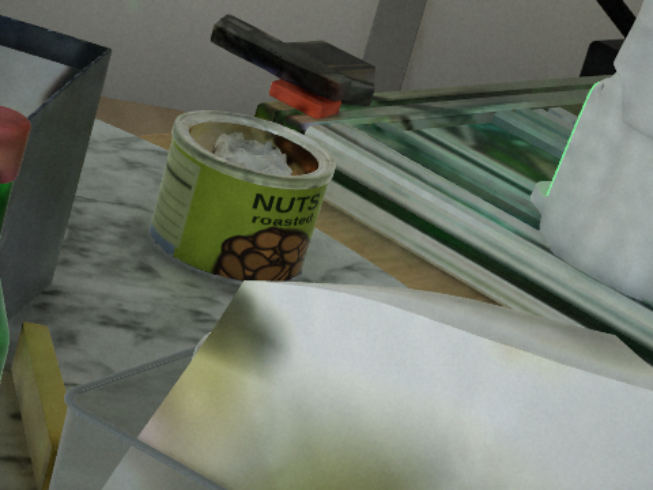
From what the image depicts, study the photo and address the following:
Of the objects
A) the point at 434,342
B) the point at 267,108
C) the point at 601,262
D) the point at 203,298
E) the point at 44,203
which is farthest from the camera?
the point at 267,108

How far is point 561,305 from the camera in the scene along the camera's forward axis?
1.383 m

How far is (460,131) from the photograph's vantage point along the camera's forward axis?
62.33 inches

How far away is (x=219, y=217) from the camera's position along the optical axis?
4.064ft

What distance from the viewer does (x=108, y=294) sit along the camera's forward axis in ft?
3.925

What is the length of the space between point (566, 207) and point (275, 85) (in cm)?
21.3

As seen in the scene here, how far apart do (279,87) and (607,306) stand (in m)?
0.273

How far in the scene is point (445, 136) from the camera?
156.4cm

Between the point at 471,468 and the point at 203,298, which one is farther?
the point at 203,298

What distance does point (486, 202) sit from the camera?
1.442 m

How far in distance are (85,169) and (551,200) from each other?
0.276 metres

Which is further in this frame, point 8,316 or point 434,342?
point 8,316

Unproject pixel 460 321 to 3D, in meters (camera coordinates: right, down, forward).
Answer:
(0.038, 0.022, 0.701)

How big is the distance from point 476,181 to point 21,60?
0.398m

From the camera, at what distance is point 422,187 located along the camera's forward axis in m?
1.436

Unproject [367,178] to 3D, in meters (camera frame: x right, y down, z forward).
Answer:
(0.024, -0.039, 1.454)

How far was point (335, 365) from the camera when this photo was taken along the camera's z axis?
73.1cm
